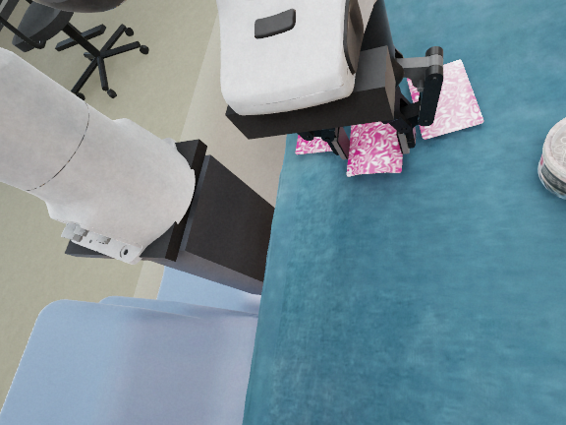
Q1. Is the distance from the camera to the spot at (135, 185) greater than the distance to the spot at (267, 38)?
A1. yes

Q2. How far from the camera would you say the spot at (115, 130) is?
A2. ~374 mm

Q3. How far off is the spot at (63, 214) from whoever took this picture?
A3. ~397 mm

